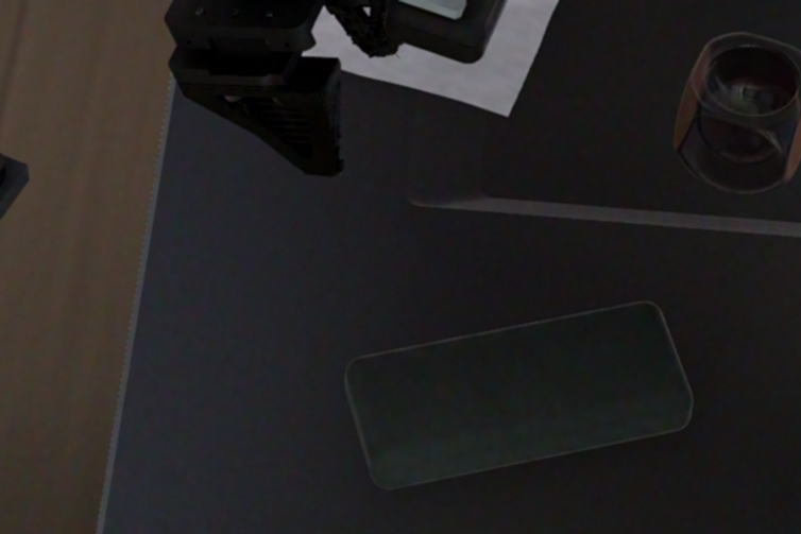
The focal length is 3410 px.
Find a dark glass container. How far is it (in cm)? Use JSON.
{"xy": [754, 80], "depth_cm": 171.4}
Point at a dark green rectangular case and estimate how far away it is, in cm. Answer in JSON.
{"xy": [473, 416], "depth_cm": 158.6}
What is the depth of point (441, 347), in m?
1.609
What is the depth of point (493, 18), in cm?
135.2
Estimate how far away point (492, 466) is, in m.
1.595
